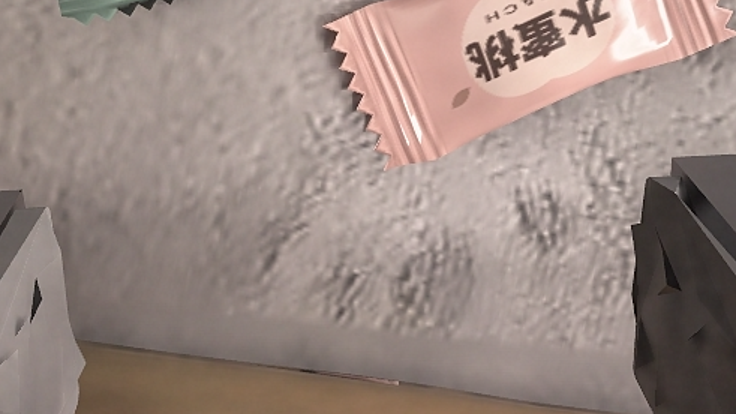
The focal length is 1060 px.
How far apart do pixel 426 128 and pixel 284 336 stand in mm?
36

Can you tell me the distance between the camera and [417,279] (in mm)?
152

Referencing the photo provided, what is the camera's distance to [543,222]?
153 mm

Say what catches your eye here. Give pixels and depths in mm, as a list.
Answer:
- pink small snack packet (453, 63): 142 mm

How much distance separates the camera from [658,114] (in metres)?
0.150

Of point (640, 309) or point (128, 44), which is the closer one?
point (640, 309)

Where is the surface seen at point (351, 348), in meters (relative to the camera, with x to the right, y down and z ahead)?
(-0.002, 0.020, 0.154)

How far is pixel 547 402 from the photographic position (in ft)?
0.517

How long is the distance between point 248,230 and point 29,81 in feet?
0.120

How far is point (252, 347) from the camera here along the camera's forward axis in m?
0.154

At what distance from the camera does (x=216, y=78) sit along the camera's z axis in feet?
0.477

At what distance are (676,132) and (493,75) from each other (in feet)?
0.093

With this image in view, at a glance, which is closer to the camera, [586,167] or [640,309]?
[640,309]

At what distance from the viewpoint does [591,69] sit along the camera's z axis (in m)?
0.144

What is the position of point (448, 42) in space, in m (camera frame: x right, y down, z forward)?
(0.011, -0.022, 0.141)

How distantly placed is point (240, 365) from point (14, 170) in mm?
42

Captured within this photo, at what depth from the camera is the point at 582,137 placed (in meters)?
0.150
